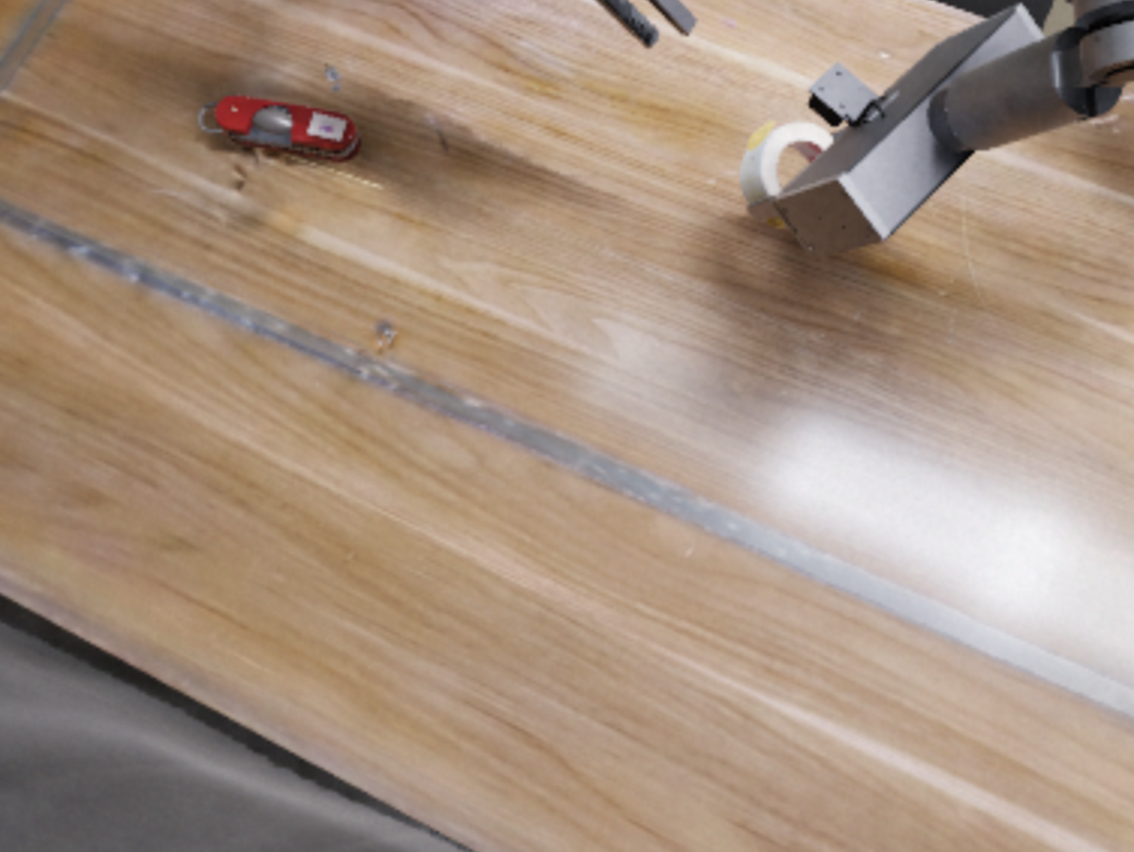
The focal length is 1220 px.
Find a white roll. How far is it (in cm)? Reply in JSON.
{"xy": [756, 167], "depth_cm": 80.7}
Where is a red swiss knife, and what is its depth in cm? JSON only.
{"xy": [284, 133], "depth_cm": 96.6}
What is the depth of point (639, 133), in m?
0.971
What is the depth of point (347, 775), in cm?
81.9
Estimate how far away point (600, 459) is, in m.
0.881
